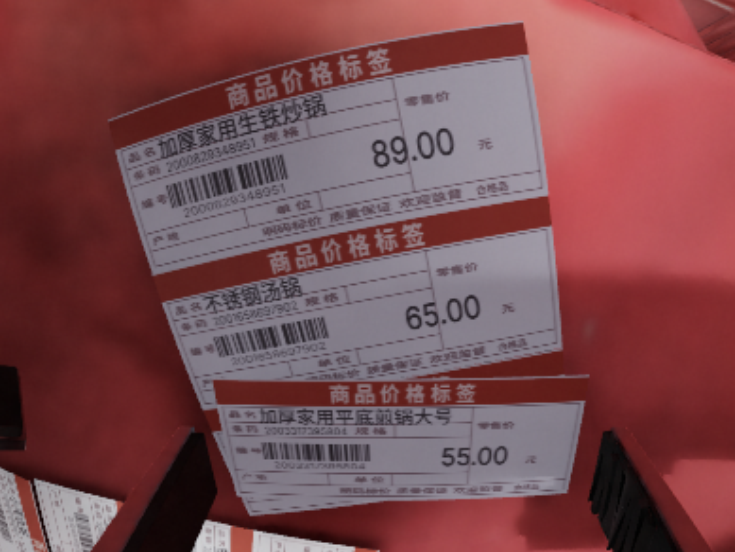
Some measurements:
By how much, and which way, is the white label at pixel (350, 443) off to the side of the gripper?
Left: 0.5 in
What's the left-right and up-down distance between where the gripper is pointing and the point at (44, 63)?
Left: 3.4 in, up: 3.9 in
